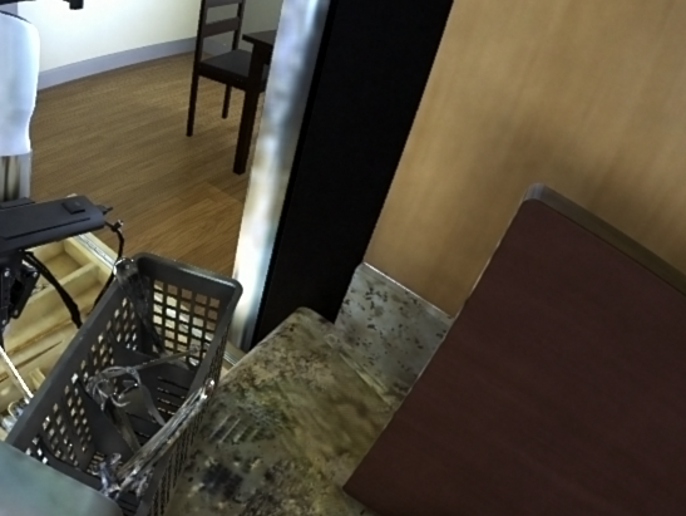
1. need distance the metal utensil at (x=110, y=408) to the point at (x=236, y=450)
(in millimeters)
154
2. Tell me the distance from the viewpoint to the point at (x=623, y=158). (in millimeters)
341
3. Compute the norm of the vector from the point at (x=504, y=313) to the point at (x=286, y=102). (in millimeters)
342
